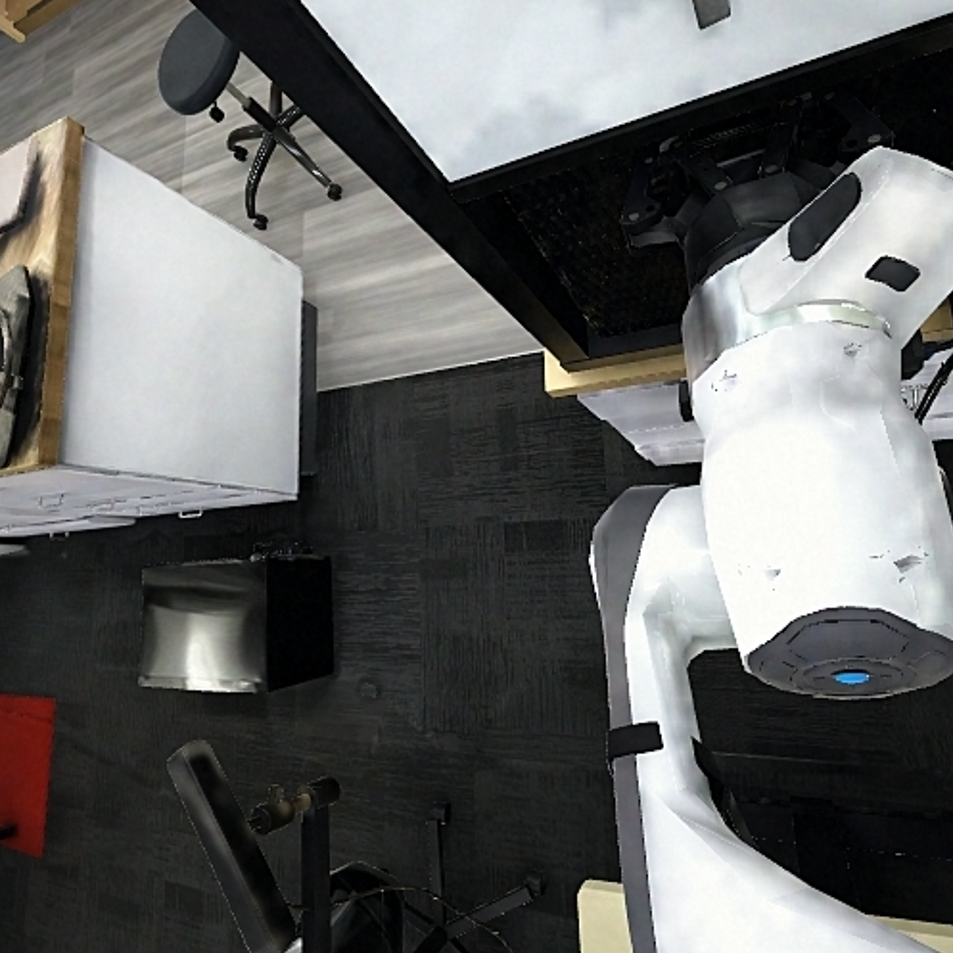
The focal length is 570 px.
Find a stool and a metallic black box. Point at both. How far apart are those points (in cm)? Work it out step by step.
Stool: pixel (194, 89), depth ≈ 174.2 cm
Metallic black box: pixel (244, 645), depth ≈ 164.1 cm
Gap across the image ≈ 166.8 cm
Depth gap = 174.2 − 164.1 = 10.1 cm
Total distance = √(gap across the image² + depth gap²) = √(166.8² + 10.1²) = 167.1 cm
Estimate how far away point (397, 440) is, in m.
1.864
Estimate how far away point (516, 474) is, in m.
1.681
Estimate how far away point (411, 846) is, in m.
1.662
